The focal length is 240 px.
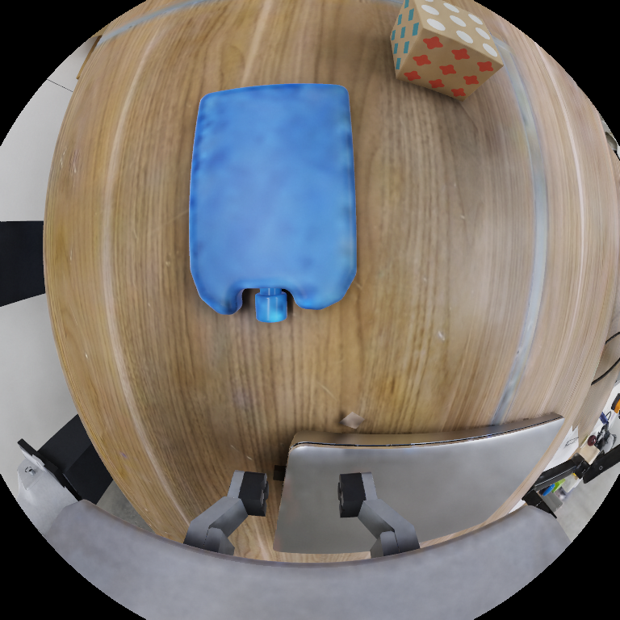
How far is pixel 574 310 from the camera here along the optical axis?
15.0cm

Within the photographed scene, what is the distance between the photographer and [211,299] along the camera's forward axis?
0.12 metres

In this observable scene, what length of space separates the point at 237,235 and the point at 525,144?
24.7cm

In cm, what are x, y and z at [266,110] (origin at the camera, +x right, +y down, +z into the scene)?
(-2.3, -10.7, 9.7)

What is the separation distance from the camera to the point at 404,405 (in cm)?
16.5

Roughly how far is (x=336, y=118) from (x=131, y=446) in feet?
1.09

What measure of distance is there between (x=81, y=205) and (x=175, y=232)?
109 mm

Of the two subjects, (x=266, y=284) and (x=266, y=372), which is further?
(x=266, y=372)

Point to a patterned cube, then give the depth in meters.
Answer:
[419,60], 0.080 meters

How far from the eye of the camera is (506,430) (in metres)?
0.16

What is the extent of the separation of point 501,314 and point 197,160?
23.2 cm

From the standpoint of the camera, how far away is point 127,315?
14.5 cm

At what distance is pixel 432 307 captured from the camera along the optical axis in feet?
0.48

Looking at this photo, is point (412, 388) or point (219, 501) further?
point (412, 388)

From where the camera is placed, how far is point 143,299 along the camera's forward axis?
14.2 centimetres

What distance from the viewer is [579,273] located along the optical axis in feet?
0.46

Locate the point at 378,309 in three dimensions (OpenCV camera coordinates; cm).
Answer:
(4.2, 0.0, 14.6)

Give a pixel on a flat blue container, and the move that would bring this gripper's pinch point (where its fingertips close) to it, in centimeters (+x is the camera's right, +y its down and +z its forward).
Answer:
(279, 181), offset (-1.2, -14.5, 1.1)

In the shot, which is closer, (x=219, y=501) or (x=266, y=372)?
(x=219, y=501)
